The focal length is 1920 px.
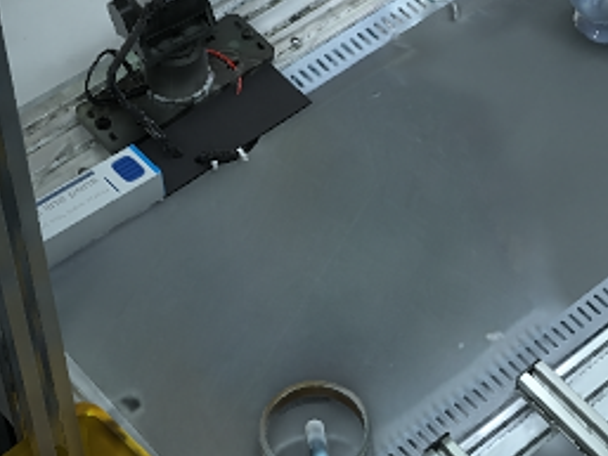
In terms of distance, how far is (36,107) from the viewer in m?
1.923

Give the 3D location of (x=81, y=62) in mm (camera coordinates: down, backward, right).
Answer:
(-166, -1932, -221)

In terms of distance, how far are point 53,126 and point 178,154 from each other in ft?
0.426

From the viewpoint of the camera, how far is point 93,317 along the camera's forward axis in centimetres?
176.3

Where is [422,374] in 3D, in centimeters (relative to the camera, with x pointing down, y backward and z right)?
(13.2, -172.6, 10.6)

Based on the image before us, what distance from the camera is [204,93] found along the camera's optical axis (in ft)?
6.193

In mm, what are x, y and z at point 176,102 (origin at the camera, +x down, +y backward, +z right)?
(-122, -1876, -124)

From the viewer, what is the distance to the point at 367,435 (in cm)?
166.9

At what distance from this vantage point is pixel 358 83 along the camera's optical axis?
1917 mm

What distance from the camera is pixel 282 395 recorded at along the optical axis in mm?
1692

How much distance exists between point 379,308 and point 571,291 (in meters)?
0.180

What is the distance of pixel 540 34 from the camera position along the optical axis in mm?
1954

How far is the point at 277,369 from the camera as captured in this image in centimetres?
173.0

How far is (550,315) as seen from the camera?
176.0cm
